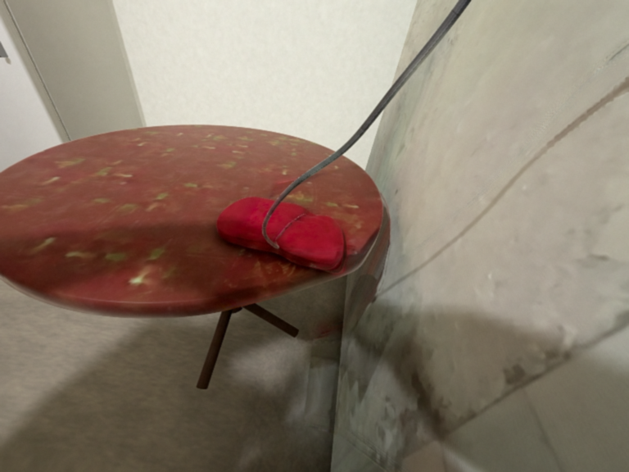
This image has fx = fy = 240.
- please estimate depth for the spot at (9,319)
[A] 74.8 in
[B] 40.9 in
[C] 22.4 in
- B
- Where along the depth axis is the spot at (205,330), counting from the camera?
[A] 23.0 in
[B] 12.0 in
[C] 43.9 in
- C
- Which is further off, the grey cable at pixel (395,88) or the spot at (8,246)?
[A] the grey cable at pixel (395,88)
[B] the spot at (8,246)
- B
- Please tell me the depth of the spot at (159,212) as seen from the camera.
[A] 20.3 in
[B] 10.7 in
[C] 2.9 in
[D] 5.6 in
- A
